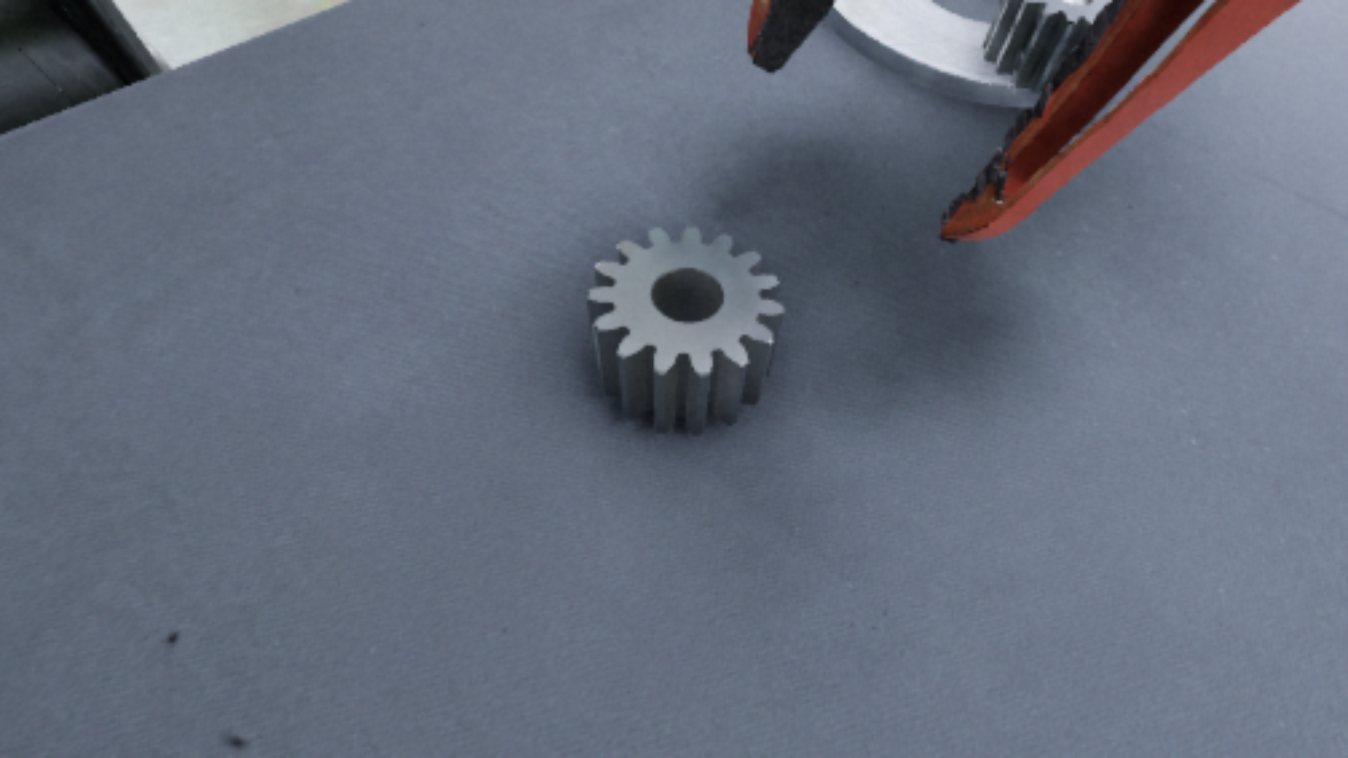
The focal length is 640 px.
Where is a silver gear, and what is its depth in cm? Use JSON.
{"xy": [660, 322], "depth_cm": 13.2}
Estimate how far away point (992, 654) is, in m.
0.130
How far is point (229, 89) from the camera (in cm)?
18.9
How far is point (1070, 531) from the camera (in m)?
0.147
